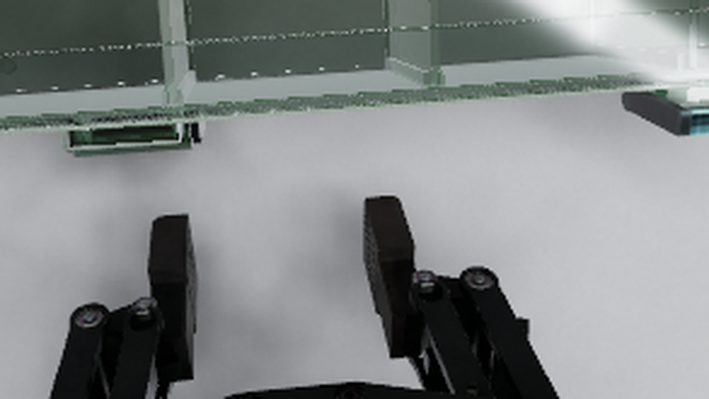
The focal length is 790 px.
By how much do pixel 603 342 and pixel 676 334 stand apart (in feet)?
0.063

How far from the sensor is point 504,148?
19.5 cm

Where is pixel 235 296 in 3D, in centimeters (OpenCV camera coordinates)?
(-2.9, 2.4, 19.4)

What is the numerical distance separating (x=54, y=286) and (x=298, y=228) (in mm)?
61

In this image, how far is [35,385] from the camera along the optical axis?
0.631ft

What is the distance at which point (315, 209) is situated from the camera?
19.2 cm

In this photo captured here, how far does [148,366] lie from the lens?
0.447 ft

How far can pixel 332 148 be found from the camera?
189 mm

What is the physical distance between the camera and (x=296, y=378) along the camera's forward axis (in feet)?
0.661

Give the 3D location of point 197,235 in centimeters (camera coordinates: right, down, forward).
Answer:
(-3.8, 0.9, 18.9)

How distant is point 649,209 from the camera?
20.4 centimetres

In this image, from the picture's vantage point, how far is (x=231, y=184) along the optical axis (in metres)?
0.188

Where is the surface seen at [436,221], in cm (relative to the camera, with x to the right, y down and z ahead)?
(2.0, 0.5, 19.7)

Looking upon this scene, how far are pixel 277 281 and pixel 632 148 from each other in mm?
93

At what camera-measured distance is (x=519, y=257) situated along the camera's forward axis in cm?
20.2
